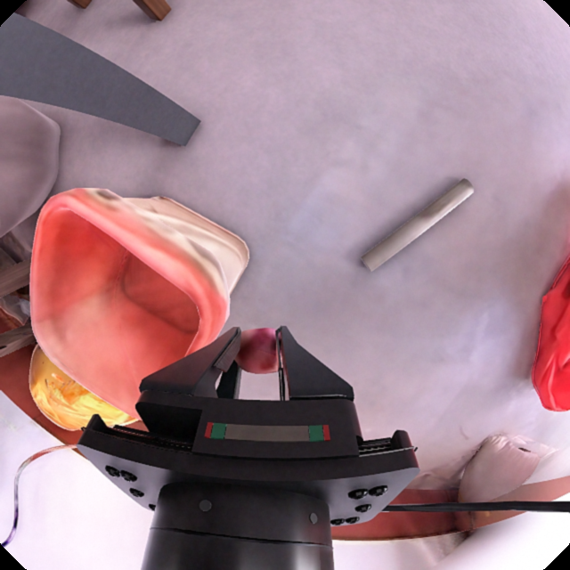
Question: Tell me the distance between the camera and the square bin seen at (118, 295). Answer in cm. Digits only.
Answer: 35.0

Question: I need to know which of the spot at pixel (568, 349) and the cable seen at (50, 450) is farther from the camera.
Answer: spot at pixel (568, 349)

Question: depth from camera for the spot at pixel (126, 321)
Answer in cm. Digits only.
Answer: 32.9

